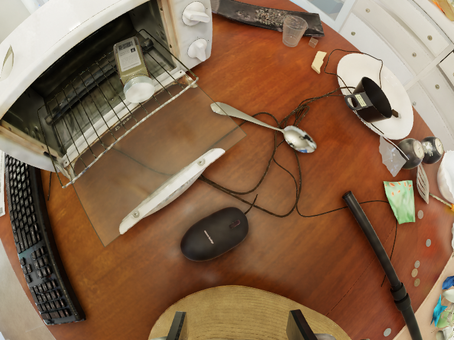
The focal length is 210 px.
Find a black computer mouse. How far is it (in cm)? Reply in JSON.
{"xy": [210, 241], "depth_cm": 27.3}
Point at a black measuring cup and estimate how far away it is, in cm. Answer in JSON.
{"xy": [370, 94], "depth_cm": 33.7}
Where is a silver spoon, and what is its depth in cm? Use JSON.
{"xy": [302, 139], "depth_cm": 33.6}
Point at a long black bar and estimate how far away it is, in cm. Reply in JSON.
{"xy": [350, 201], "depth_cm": 30.7}
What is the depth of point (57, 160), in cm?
28.1
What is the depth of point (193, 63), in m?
0.35
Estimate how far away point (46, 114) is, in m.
0.32
